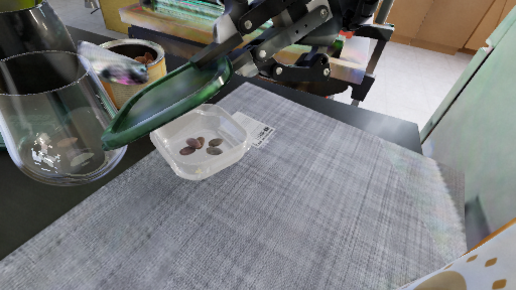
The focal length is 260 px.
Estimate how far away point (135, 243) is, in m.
0.214
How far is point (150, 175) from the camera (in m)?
0.265
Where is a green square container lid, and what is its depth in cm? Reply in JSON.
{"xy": [118, 134], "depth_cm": 14.8}
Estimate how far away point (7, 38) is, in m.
0.268
